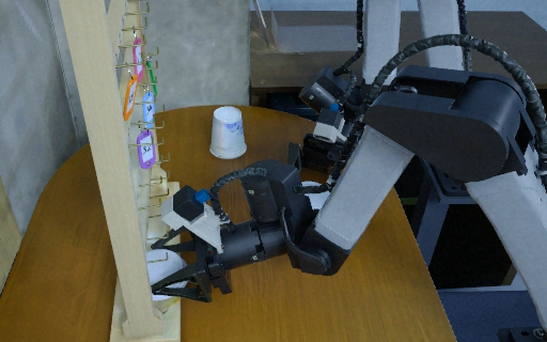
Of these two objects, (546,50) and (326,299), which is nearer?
(326,299)

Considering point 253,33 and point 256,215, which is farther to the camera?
point 253,33

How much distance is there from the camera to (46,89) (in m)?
0.938

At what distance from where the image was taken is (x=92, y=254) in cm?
78.2

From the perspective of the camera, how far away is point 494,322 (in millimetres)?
1031

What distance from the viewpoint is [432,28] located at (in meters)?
0.801

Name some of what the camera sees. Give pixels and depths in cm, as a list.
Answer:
- purple tag [150, 153]: 59.4 cm
- white cup [233, 145]: 96.2 cm
- orange tag [130, 93]: 49.3 cm

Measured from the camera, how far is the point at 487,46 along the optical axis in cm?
45.6

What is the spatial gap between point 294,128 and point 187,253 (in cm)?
37.9

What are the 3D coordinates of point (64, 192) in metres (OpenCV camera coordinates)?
(-0.348, 0.036, 0.884)

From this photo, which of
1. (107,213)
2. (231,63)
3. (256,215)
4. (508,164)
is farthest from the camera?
(231,63)

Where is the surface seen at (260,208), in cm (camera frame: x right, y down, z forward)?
(-1.6, 4.7, 65.7)

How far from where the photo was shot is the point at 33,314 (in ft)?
2.290

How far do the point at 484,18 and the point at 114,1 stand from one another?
3.783 feet

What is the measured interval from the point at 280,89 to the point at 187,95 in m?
0.193

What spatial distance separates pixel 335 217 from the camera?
0.601 meters

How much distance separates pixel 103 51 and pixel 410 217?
1471 mm

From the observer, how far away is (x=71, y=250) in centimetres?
78.7
